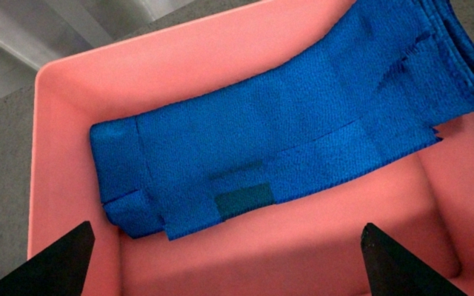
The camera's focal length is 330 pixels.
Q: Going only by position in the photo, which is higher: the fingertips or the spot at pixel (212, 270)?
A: The fingertips
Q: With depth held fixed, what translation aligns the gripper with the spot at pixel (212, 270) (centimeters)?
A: 1.8 centimeters left, 16.8 centimeters down
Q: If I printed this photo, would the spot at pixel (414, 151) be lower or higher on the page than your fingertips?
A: Higher
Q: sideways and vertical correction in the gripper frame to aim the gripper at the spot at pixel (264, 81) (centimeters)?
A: 2.8 centimeters right, 3.0 centimeters down
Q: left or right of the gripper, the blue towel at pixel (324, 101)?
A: Right
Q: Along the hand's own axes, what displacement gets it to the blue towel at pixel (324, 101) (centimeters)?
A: 7.8 centimeters right, 3.6 centimeters down, 18.6 centimeters forward
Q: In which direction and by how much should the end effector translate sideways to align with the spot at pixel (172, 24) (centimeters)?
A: 7.4 centimeters left
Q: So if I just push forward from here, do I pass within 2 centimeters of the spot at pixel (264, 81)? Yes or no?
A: No
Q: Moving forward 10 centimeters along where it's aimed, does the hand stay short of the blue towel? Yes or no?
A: Yes
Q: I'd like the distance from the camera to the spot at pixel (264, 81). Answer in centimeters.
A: 30.7 centimeters
